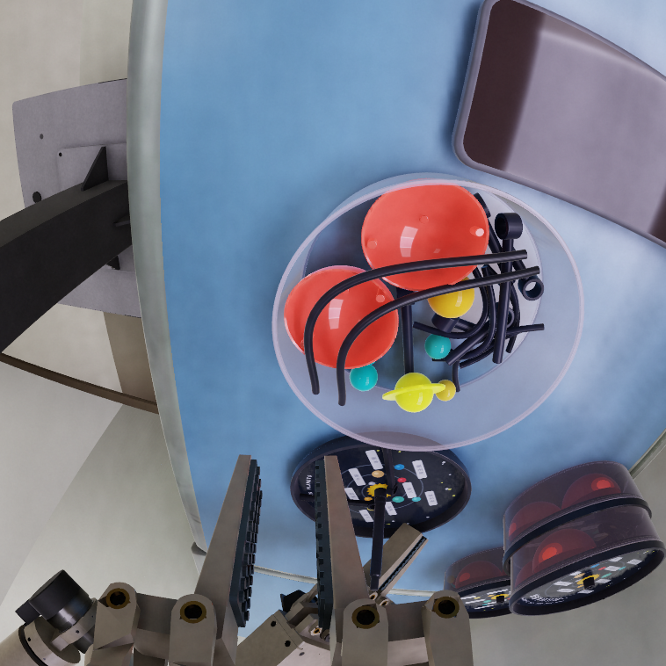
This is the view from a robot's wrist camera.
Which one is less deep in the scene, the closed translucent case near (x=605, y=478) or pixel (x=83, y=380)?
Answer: the closed translucent case near (x=605, y=478)
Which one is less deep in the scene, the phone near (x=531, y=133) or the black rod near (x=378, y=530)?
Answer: the phone
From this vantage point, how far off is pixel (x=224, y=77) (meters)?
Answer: 0.126 m
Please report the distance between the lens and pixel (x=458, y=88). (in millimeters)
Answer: 122 mm
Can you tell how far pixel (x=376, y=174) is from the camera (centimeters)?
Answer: 14.6 cm
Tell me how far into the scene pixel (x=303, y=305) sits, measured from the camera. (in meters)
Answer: 0.166 m
